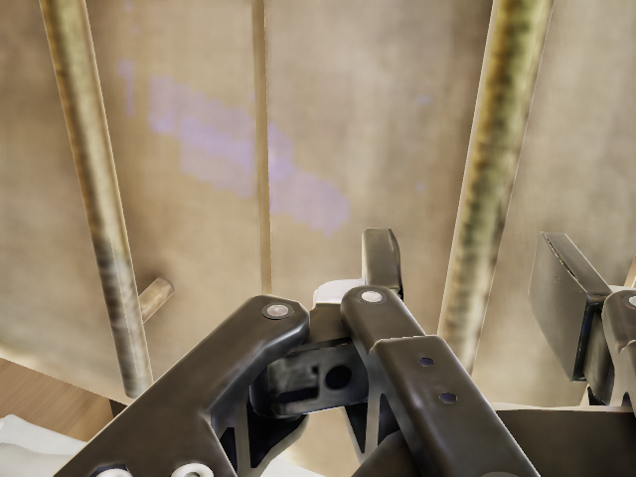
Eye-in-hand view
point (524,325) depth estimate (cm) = 20.4
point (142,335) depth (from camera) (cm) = 24.4
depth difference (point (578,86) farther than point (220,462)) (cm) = 7.8
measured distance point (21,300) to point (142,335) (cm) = 10.4
